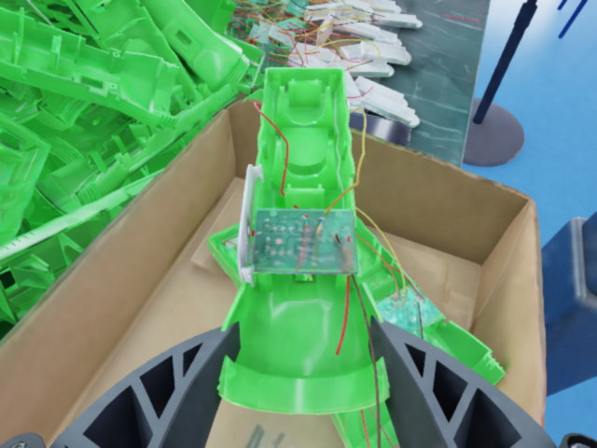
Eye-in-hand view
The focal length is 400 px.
Prompt: Could you work out the distance between the point at (520, 28) and the standing fan at (492, 148)?
Response: Estimated: 37.5 centimeters.

Prompt: Relative to the camera, is the point at (405, 263) farther off than the standing fan at (492, 148)?
Response: No.

Prompt: How much farther than the point at (372, 426) is the green housing at (149, 84) from the camera?
Response: Close to 5.8 centimeters.

Prompt: Find out if the green circuit board at (336, 243) is farther than 30 centimeters from the camera
Response: No.

Prompt: Find the distance between the point at (189, 72) and the camera.
Response: The depth is 32.2 centimeters.

Prompt: Tell me the distance between the camera and the point at (132, 417).
Response: About 9.7 centimeters from the camera.

Prompt: How far would I have to move to get from the green circuit board at (336, 243) to the green housing at (149, 84) in a straight line?
Response: I get 21.6 centimeters.

